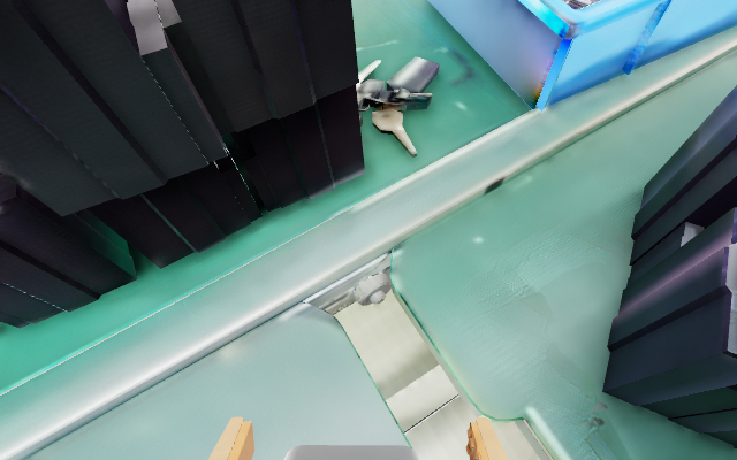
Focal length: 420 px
### How far away does the spot at pixel (203, 437) sit from the point where this was shot?
About 29.8 centimetres.

### Is the spot at pixel (586, 207) less than 20 centimetres away from where the picture was taken?
No.

### how far away is the spot at pixel (541, 31) from the camera in this shot
About 35.5 centimetres.

### From the camera's point of view, is the spot at pixel (221, 160) more than 20 centimetres away?
Yes.

### Please tell me the depth of the spot at pixel (454, 353) as seen from the camera.
About 31.5 centimetres.

